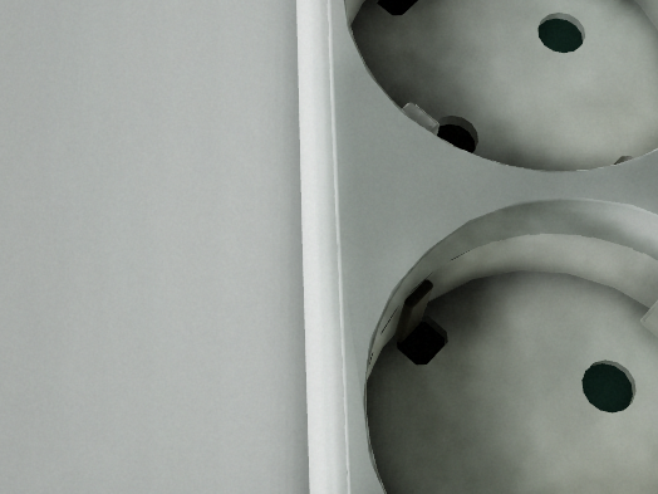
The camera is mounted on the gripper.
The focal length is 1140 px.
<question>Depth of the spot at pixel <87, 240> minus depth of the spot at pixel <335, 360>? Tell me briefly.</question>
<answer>Roughly 0.05m farther from the camera.</answer>
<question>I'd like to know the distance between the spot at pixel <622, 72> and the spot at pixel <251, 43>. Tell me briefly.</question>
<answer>Just about 0.05m.</answer>
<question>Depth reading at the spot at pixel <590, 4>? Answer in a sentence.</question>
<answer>The spot at pixel <590, 4> sits about 0.13m away.</answer>
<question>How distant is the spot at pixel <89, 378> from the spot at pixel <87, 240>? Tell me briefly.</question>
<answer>0.02m</answer>
